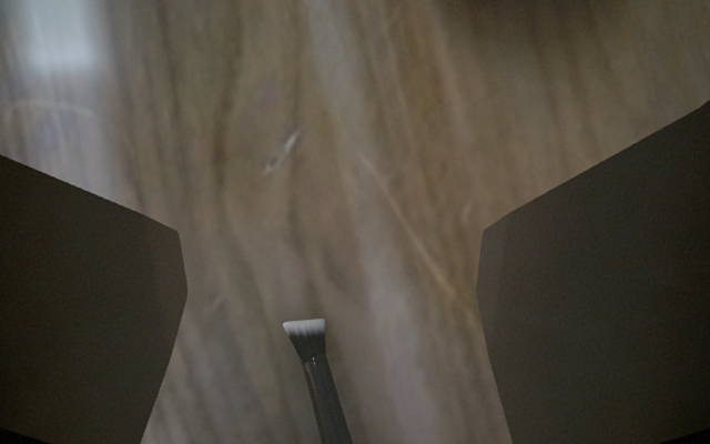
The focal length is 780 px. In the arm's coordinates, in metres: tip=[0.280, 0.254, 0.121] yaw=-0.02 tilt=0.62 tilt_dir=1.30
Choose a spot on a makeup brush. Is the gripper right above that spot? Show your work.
Makeup brush: pixel (303, 342)
Spot straight below the gripper: (280, 238)
Offset right in the picture ≈ 0.006 m
Offset up in the picture ≈ -0.026 m
Picture right, in the arm's axes = (cos(yaw), sin(yaw)) = (cos(-0.02), sin(-0.02)) = (1.000, -0.020)
Picture up, in the arm's axes = (-sin(yaw), cos(yaw)) = (0.020, 1.000)
Move = offset right * picture right + offset up * picture up = 0.006 * (1.000, -0.020) + (-0.026) * (0.020, 1.000) = (0.005, -0.026) m
Goal = tip + move = (0.280, 0.254) + (0.005, -0.026) = (0.285, 0.228) m
Length of the move = sqrt(0.005^2 + (-0.026)^2) = 0.026 m
Lined up (within 0.02 m)? 0.026 >= 0.02, so no
